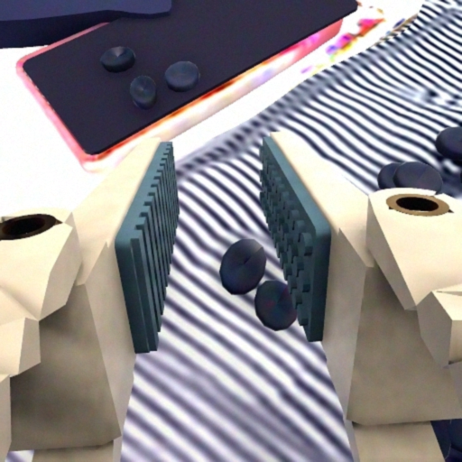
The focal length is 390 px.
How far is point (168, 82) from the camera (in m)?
0.16
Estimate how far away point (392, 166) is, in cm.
14.1
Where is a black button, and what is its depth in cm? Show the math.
Position in the image: (251, 267)
Opposite edges: (238, 295), (247, 238)
Size in the image = √((247 − 238)² + (295 − 238)²) = 58 px
Real size ≈ 1.9 cm
Depth = focal length × real size ÷ size in the image = 390 × 1.9 ÷ 58 = 12.8 cm
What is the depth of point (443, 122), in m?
0.15
